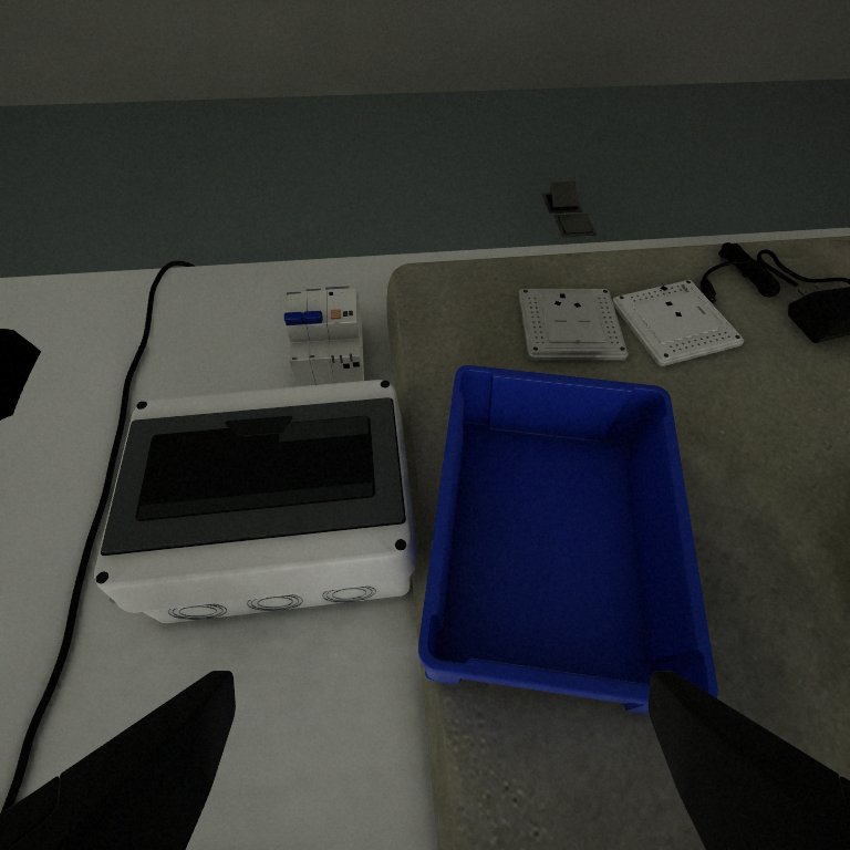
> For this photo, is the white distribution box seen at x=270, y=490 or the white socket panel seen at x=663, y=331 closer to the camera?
the white distribution box
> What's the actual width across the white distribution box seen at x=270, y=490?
19.0 centimetres
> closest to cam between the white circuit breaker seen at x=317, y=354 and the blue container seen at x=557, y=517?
the blue container
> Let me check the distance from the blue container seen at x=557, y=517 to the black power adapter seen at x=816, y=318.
31.0 centimetres
